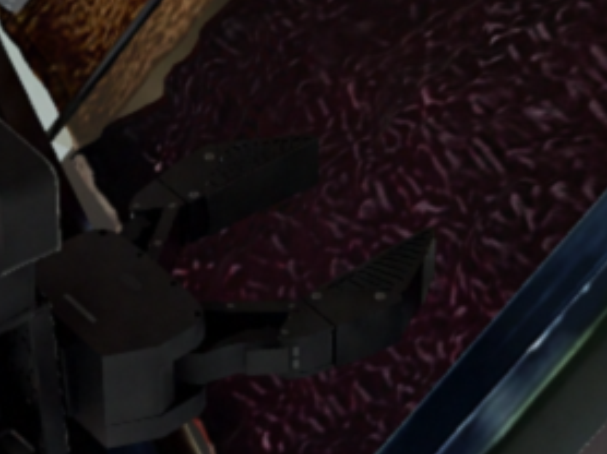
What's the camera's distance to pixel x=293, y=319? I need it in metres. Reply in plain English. That's 1.31 m.
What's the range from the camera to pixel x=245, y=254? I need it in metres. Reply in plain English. Around 1.58 m.
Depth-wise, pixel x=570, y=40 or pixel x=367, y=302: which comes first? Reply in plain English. pixel x=367, y=302
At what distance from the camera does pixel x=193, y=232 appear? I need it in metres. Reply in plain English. The camera is 1.39 m from pixel x=193, y=232.
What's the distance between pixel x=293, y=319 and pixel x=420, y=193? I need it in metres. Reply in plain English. roughly 0.24 m
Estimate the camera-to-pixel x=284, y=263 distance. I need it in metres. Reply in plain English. Looks like 1.57 m.
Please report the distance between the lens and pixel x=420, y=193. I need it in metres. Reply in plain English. It's 1.54 m away.
